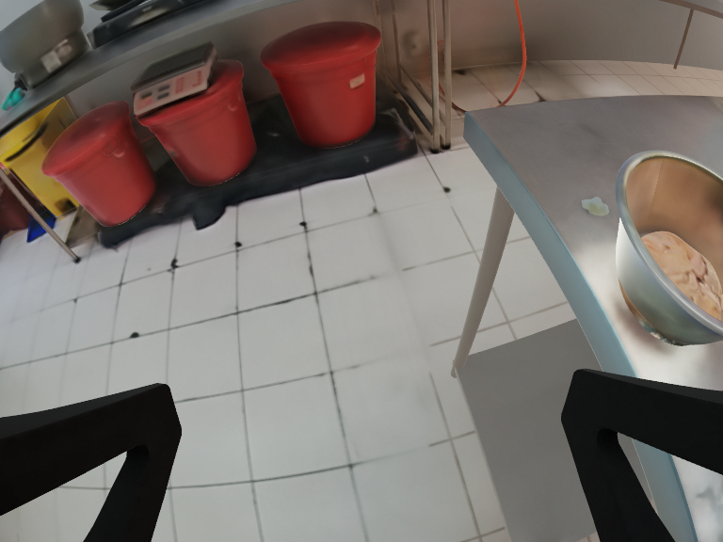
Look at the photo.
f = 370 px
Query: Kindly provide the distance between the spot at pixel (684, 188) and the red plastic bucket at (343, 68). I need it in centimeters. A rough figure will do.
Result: About 125 centimeters.
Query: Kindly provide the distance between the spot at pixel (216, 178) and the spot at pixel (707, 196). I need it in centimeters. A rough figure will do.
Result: About 163 centimeters.
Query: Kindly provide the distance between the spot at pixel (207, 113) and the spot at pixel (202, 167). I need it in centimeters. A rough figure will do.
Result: About 27 centimeters.
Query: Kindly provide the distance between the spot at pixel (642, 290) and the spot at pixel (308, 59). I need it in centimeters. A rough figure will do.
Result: About 131 centimeters.
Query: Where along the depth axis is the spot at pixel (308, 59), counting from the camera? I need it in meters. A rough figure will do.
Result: Its depth is about 1.19 meters.
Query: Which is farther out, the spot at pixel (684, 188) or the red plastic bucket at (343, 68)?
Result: The red plastic bucket at (343, 68), it's more distant.
